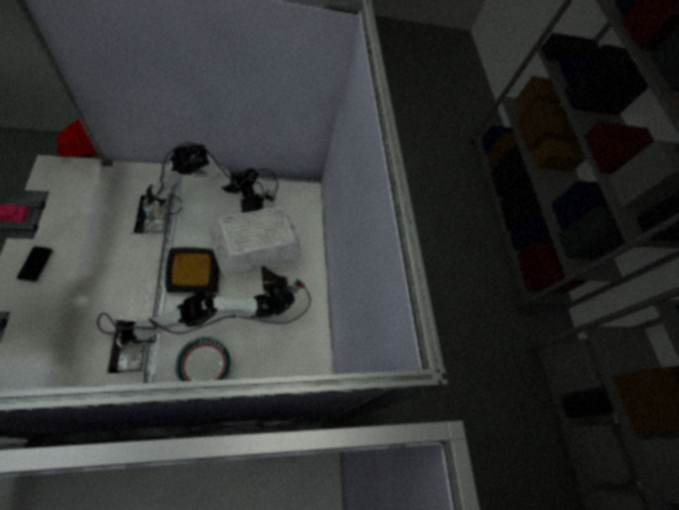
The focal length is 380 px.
### How long is the white plastic basket at (231, 267) in reality?
(a) 0.21 metres
(b) 0.61 metres
(c) 0.35 metres
(d) 1.05 metres
c

### Along the viewing direction, how far away is the white plastic basket at (231, 267)?
(a) 0.83 metres
(b) 1.55 metres
b

### Edge to edge, how wide is the white plastic basket at (231, 267)?
(a) 0.45 metres
(b) 0.23 metres
b

### How far do you reckon the phone at (39, 259) is from the yellow brown square plate at (190, 272)?
(a) 0.60 metres
(b) 0.17 metres
(c) 0.32 metres
a

### How far does the phone lie from the point of view of this shot?
(a) 0.74 metres
(b) 1.59 metres
b

